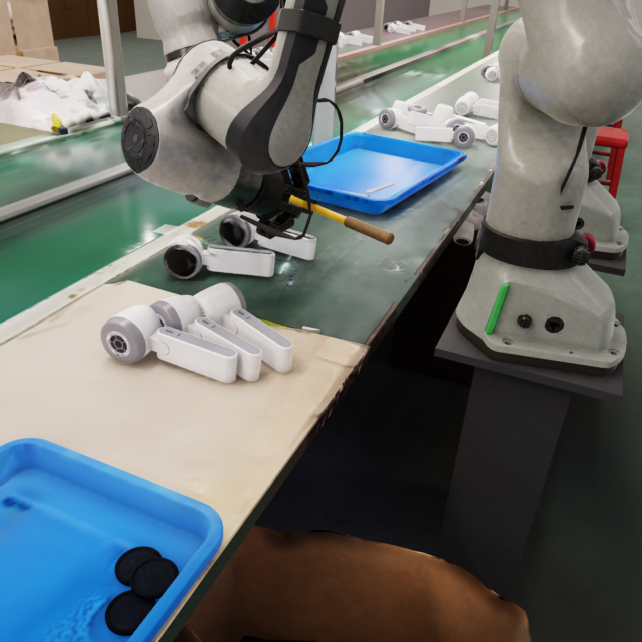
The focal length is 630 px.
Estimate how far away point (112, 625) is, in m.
0.462
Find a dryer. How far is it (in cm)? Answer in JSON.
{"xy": [172, 344], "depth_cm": 73.9}
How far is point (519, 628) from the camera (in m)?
0.799
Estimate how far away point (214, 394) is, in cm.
71.7
